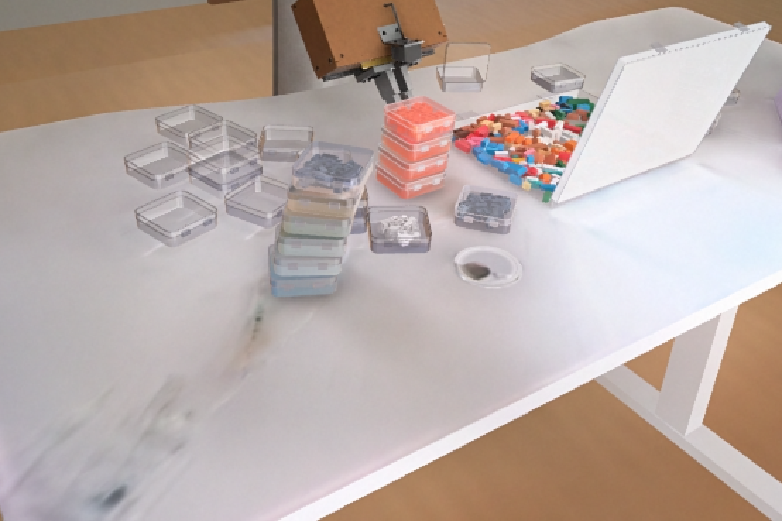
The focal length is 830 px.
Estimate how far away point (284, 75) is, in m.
1.486
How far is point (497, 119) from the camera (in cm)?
98.1
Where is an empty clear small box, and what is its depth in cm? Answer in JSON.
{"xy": [568, 78], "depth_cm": 109.1}
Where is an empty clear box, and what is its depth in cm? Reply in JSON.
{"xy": [177, 218], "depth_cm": 73.8}
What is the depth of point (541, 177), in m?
0.869
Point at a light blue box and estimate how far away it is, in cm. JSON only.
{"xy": [298, 290], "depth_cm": 67.6}
